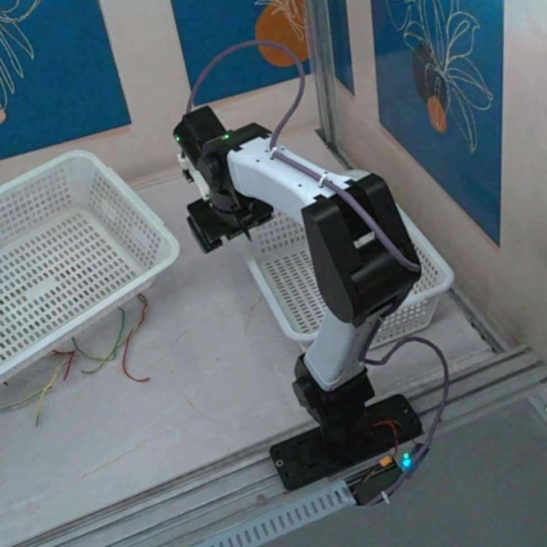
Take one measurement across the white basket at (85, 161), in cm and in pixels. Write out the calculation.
Real size ≈ 25.4 cm
Edge pixels: (4, 183), (95, 321)
Size in the image = √((95 - 4)² + (321 - 183)²) = 165 px
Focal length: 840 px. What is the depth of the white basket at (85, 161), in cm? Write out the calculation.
Depth = focal length · real size / size in the image = 840 · 25.4 / 165 = 129.3 cm
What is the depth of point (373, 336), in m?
0.928
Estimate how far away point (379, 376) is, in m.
1.230
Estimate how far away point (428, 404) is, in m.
1.183
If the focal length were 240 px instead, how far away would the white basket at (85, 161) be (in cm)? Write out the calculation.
Depth = focal length · real size / size in the image = 240 · 25.4 / 165 = 36.9 cm
